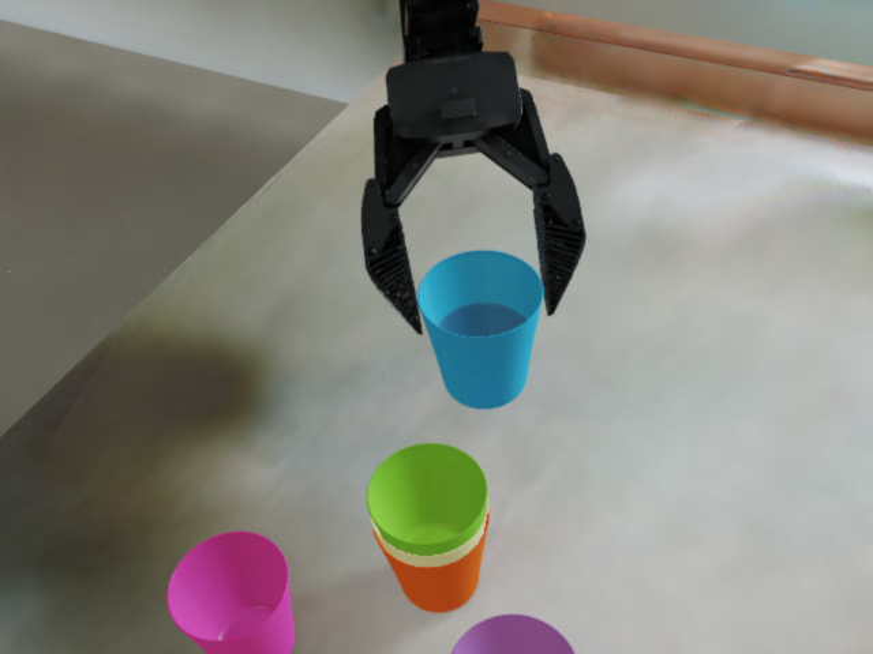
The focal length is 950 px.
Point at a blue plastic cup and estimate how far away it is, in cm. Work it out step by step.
Position in the image: (467, 320)
Opposite edges: (458, 401), (489, 250)
Apparent size = √((489 - 458)² + (401 - 250)²) = 154 px
True size ≈ 10.2 cm
Depth = focal length · true size / apparent size = 950 · 10.2 / 154 = 62.9 cm
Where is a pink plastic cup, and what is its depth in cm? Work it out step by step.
Position in the image: (229, 578)
Opposite edges: (167, 592), (290, 592)
Apparent size = 290 - 167 = 123 px
True size ≈ 8.1 cm
Depth = focal length · true size / apparent size = 950 · 8.1 / 123 = 62.6 cm
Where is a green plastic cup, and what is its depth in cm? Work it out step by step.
Position in the image: (403, 500)
Opposite edges: (367, 499), (486, 499)
Apparent size = 486 - 367 = 119 px
True size ≈ 7.9 cm
Depth = focal length · true size / apparent size = 950 · 7.9 / 119 = 63.1 cm
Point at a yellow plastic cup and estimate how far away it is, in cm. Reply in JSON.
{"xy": [438, 562], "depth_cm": 60.4}
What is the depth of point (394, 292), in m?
0.58
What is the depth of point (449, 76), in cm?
57.3
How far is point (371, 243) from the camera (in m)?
0.58
